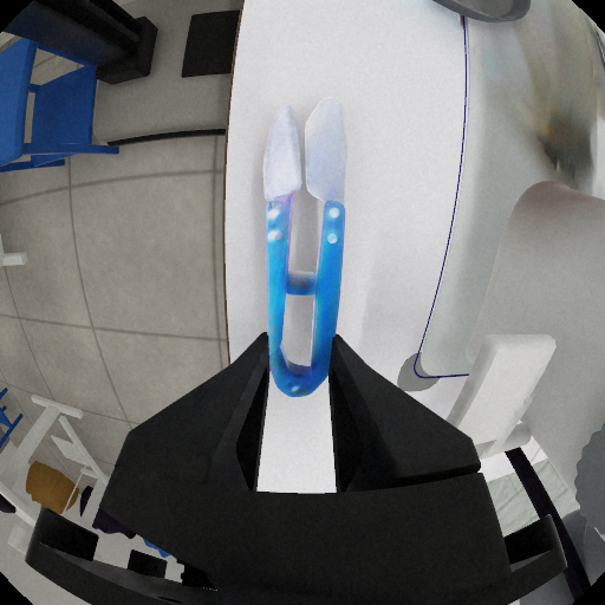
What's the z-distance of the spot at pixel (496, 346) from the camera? The spot at pixel (496, 346) sits about 2.5 in away.
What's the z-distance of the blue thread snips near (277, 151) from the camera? The blue thread snips near (277, 151) sits about 3.1 in away.
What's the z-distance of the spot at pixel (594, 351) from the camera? The spot at pixel (594, 351) sits about 2.5 in away.
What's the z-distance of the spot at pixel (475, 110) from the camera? The spot at pixel (475, 110) sits about 3.7 in away.
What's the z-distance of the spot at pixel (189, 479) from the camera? The spot at pixel (189, 479) sits about 1.4 in away.
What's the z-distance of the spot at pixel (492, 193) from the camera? The spot at pixel (492, 193) sits about 4.4 in away.
